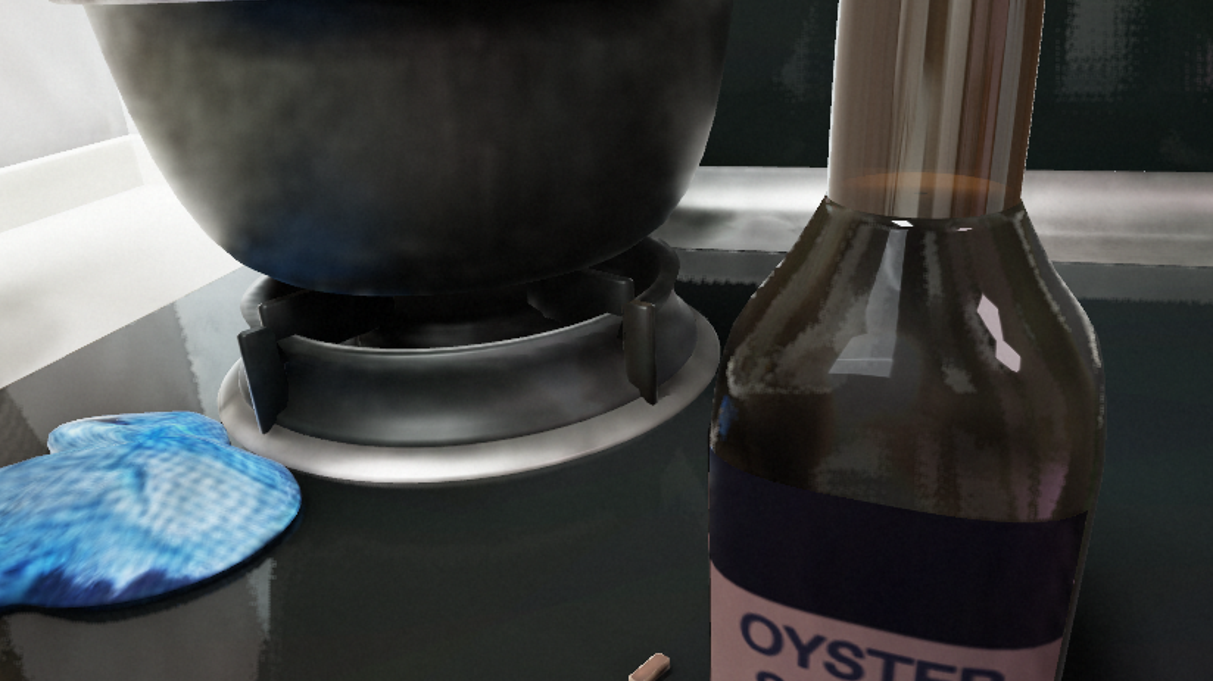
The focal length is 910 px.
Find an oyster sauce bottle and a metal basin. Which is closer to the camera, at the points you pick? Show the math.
Oyster sauce bottle: at (907, 305), depth ≈ 14.1 cm
Metal basin: at (317, 130), depth ≈ 26.7 cm
Comparison: 14.1 < 26.7
Closer: oyster sauce bottle
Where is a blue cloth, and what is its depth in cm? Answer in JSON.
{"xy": [74, 550], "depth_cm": 27.2}
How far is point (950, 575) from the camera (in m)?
0.150
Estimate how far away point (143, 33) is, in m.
0.270
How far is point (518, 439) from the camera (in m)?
0.325
